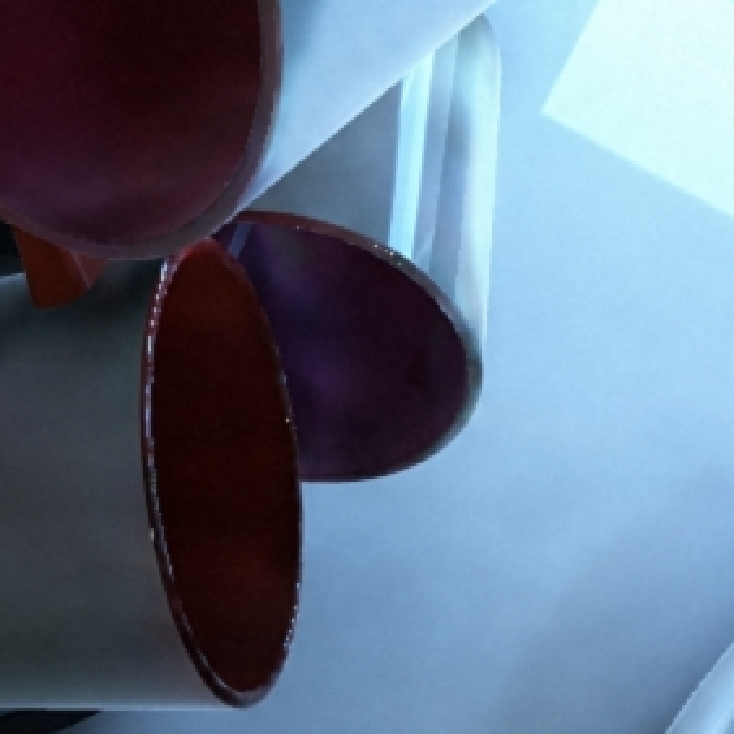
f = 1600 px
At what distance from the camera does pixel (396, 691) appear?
45.3 centimetres
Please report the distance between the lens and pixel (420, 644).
46.4 centimetres
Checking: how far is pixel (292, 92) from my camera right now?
21.0 centimetres
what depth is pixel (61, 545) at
26.7 centimetres
